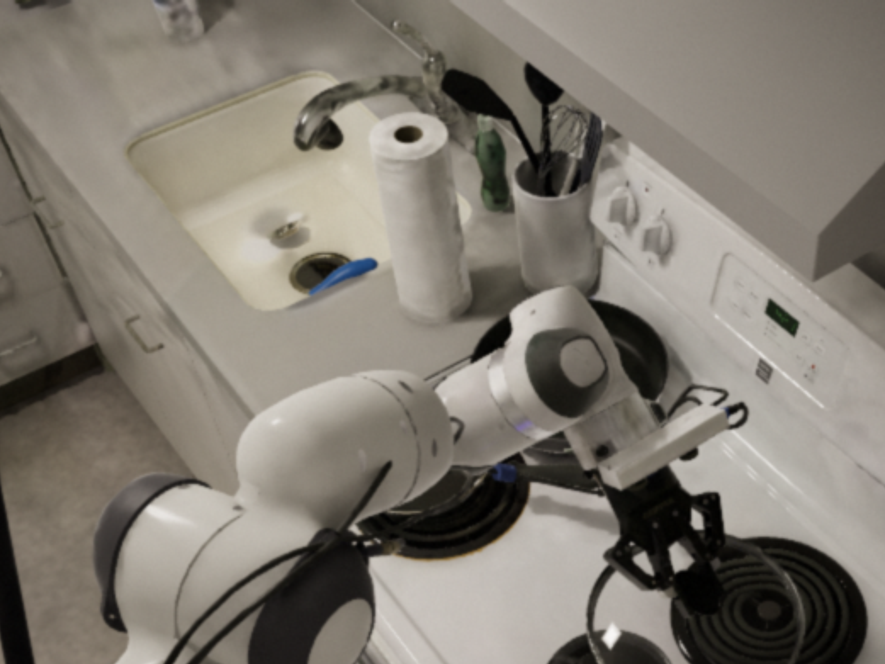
Operator: I'm curious how wide the white paper towel roll is.
Robot: It's about 10 cm across.
Operator: What's the range from the camera to the white paper towel roll?
Robot: Estimated at 174 cm.
